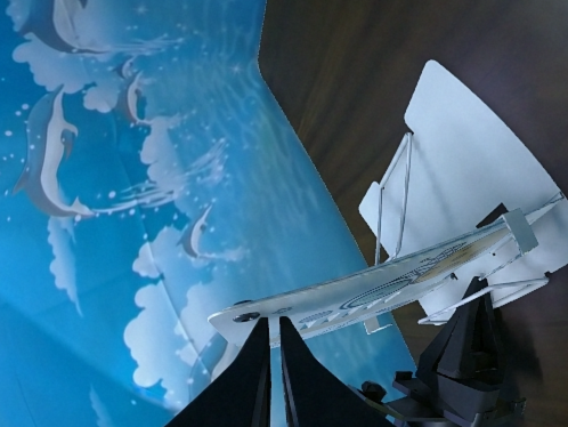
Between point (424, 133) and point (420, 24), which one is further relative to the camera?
point (424, 133)

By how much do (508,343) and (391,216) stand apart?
0.169 meters

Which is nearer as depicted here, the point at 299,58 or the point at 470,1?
the point at 470,1

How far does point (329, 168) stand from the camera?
378 millimetres

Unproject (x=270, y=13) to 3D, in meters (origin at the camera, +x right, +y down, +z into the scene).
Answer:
(-0.017, -0.265, 0.335)

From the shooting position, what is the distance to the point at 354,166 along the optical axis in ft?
1.060

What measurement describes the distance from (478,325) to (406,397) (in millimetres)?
81

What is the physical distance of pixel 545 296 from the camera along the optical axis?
14.5 centimetres

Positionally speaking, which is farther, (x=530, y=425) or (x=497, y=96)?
(x=530, y=425)

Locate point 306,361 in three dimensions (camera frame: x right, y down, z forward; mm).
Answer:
(6, 36, 68)

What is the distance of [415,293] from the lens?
0.225 m

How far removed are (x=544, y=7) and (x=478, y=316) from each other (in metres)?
0.217

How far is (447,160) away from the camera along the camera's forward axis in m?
0.197

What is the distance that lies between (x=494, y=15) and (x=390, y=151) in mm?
155

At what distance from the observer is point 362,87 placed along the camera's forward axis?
25.4 centimetres

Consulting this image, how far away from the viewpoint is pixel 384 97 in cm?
23.3

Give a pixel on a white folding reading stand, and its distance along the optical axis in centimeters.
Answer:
(452, 185), 20.2 centimeters

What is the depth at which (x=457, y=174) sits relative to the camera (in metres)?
0.193
